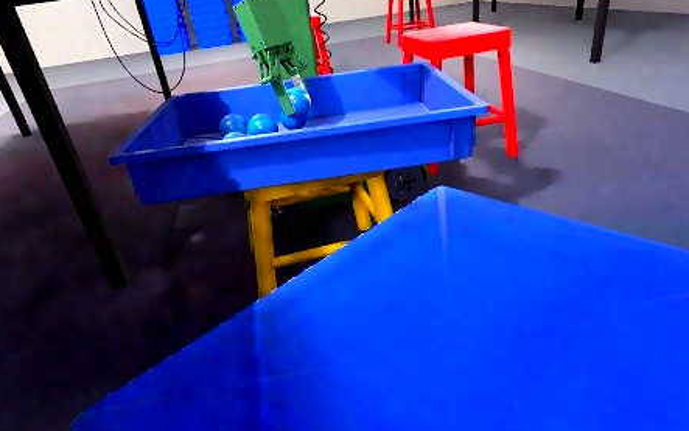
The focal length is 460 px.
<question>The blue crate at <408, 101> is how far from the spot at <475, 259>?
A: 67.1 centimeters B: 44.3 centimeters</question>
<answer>A</answer>
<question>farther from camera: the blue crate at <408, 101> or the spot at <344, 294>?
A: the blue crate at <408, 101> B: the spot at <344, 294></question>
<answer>A</answer>
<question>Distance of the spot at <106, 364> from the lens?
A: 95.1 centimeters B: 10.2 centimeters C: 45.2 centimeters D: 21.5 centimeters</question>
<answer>A</answer>
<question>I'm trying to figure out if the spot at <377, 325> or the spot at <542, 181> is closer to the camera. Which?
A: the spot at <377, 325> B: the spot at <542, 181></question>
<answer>A</answer>
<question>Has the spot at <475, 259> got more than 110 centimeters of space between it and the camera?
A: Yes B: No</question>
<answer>B</answer>
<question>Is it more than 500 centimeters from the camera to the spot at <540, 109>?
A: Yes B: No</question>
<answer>B</answer>
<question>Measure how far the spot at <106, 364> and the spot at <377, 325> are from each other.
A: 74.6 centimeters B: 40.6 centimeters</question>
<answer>A</answer>
